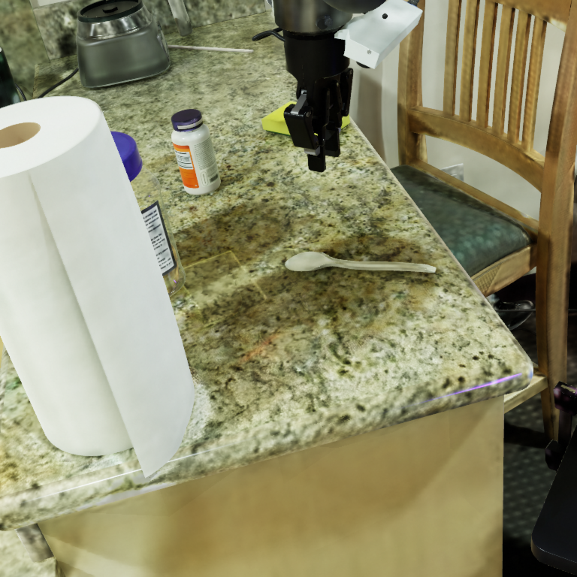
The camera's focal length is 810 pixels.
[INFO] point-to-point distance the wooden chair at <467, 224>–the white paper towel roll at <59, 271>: 106.3 cm
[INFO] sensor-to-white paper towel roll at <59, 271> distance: 60.7 cm
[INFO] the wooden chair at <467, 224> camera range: 153.3 cm
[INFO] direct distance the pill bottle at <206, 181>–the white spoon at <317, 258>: 24.7 cm
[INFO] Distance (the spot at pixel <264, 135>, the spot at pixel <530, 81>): 56.8 cm
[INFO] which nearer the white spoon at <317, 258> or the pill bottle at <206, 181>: The white spoon
